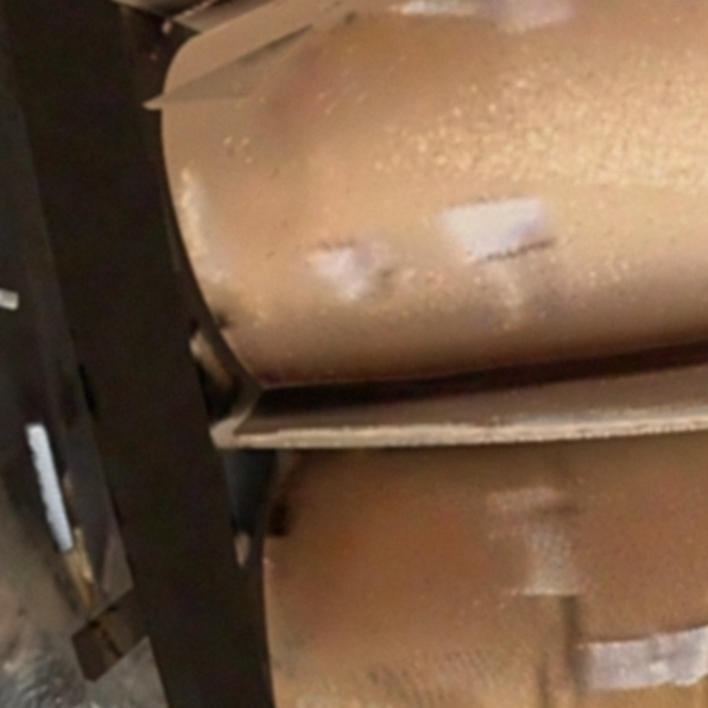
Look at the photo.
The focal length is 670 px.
**What depth does the camera see pixel x=487, y=394 at? Reply in plain English.**
Depth: 0.311 meters.

**Q: distance between pixel x=487, y=394 and pixel x=379, y=436? Reply in plain English.**
I get 0.054 meters.

**distance camera pixel x=676, y=346
Reply in plain English.**
0.310 meters or so.

